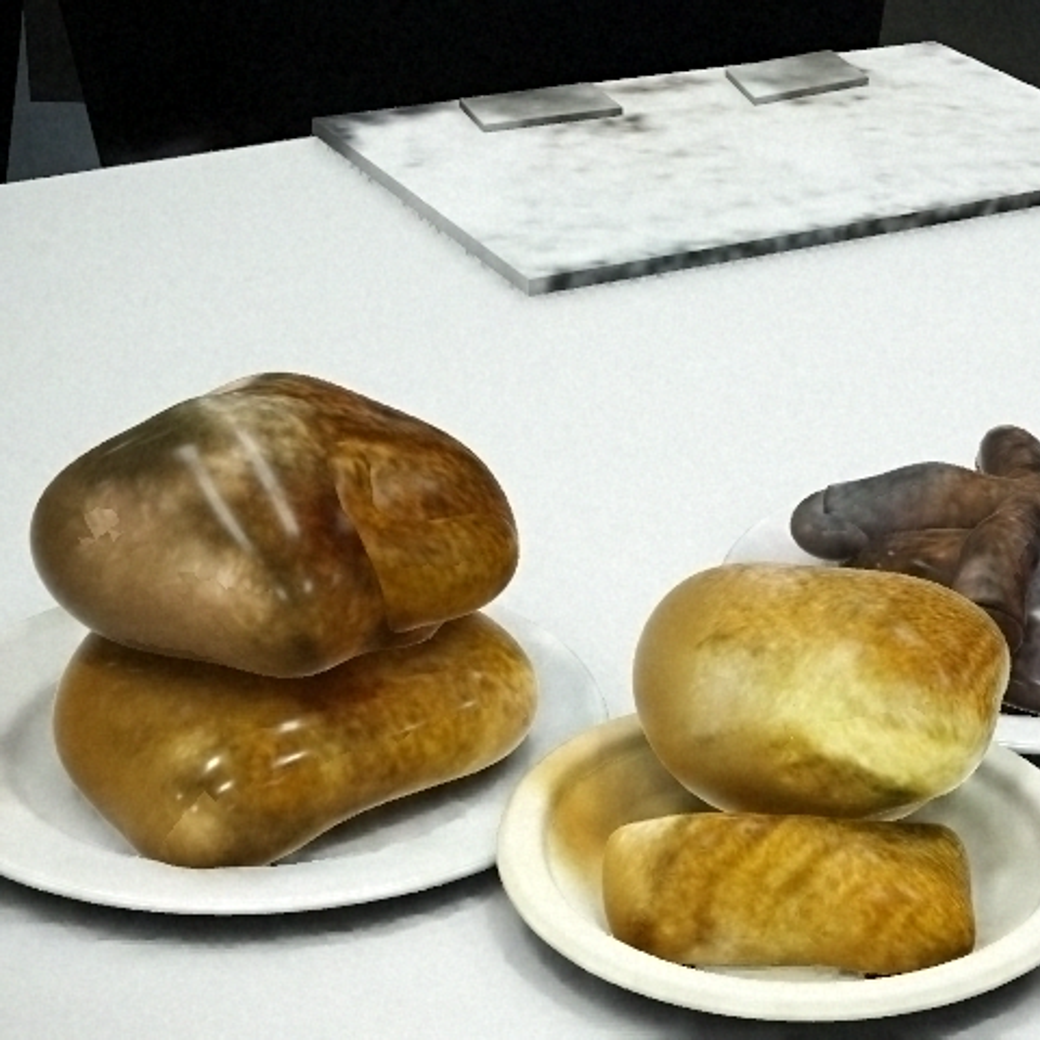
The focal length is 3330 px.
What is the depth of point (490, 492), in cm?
87.9
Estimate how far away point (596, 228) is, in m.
1.25
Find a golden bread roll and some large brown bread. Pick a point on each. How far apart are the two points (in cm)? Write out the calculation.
Golden bread roll: pixel (815, 709), depth ≈ 80.1 cm
Large brown bread: pixel (347, 499), depth ≈ 84.7 cm
Offset across the image ≈ 12.8 cm
Depth offset = 84.7 - 80.1 = 4.6 cm
Distance = √(offset across the image² + depth offset²) = √(12.8² + 4.6²) = 13.6 cm
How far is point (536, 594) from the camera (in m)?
0.99
